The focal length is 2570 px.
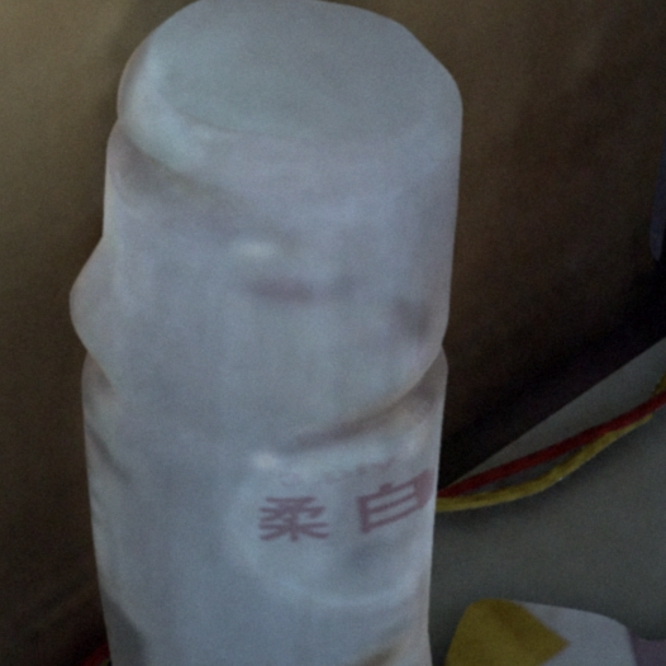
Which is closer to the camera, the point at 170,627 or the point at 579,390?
the point at 170,627

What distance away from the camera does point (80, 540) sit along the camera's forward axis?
55.6cm

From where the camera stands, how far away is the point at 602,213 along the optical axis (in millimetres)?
634

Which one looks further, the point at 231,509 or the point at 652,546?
the point at 652,546

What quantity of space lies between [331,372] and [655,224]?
52.90 inches

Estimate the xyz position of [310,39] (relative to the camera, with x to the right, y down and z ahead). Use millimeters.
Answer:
(-4, -49, 432)

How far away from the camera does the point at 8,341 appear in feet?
1.638

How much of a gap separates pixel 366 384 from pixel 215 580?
0.064 m

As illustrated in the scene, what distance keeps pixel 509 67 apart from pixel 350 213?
0.158 m

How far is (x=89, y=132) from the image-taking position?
481mm

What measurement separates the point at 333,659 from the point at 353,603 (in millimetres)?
17

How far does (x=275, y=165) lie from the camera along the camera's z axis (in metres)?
0.417

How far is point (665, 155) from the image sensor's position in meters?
1.820

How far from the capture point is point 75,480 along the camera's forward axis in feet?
1.779

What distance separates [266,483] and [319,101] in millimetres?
82

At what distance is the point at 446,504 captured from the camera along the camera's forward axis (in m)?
0.598

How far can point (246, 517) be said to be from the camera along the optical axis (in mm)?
477

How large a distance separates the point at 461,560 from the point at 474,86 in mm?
112

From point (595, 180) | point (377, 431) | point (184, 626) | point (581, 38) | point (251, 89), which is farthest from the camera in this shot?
point (595, 180)

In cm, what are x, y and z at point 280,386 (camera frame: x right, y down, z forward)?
(-0.9, 0.9, 45.1)

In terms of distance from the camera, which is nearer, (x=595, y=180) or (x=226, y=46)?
(x=226, y=46)

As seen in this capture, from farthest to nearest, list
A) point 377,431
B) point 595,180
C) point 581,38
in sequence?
point 595,180
point 581,38
point 377,431

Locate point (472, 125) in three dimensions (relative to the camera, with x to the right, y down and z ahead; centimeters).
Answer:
(3.1, -4.6, 57.1)
